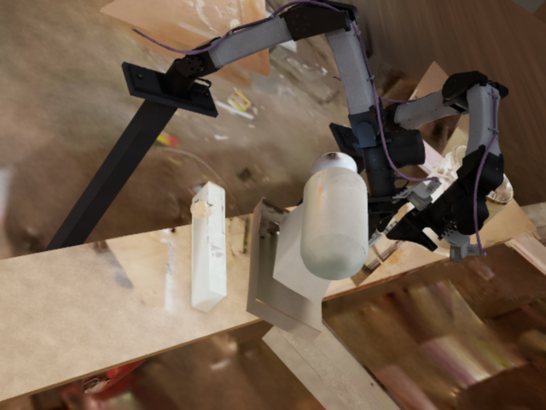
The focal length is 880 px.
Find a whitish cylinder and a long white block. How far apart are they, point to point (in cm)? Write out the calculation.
Whitish cylinder: at (336, 190), depth ≈ 162.7 cm
Long white block: at (211, 284), depth ≈ 152.8 cm
Offset across the image ≈ 27.9 cm
Depth offset = 162.7 - 152.8 = 9.9 cm
Straight-line distance = √(offset across the image² + depth offset²) = √(27.9² + 9.9²) = 29.6 cm
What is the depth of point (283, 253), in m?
1.679
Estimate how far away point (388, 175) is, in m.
1.851
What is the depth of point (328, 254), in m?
1.550
